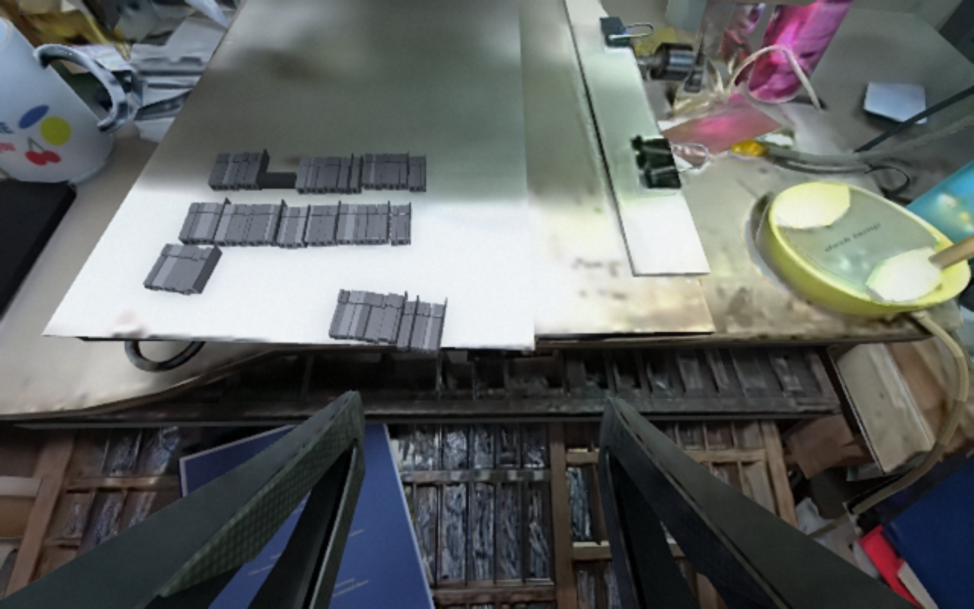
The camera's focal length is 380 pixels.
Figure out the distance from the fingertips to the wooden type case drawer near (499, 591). 40 cm.
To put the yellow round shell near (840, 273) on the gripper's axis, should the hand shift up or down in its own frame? Down.
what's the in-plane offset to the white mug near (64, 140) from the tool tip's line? 35 cm to the left and 4 cm up.
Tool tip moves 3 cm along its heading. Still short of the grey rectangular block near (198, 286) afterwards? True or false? True.
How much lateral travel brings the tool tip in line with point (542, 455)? 7 cm to the right.
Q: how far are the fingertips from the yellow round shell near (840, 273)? 35 cm.
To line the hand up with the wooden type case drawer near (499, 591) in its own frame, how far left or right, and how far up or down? 1 cm to the right and 38 cm down.
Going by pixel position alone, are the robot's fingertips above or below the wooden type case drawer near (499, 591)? Above.
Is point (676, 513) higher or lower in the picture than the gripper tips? Lower.
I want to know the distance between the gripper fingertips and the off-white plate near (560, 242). 13 cm.
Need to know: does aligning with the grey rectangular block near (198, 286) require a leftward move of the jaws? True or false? True.
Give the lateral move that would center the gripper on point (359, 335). 5 cm to the left.
